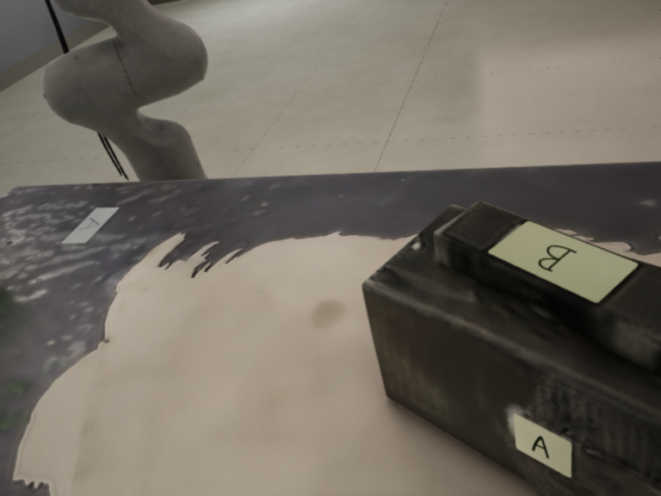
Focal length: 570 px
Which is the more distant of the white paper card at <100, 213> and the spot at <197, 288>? white paper card at <100, 213>
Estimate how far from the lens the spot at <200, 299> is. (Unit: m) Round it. 0.54
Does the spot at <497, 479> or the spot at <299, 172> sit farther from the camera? spot at <299, 172>
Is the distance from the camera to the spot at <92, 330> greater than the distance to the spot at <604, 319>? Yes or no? yes
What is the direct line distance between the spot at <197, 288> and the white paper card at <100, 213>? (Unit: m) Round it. 0.24
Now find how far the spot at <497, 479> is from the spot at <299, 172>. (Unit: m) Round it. 1.96
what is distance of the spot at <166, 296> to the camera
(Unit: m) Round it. 0.55
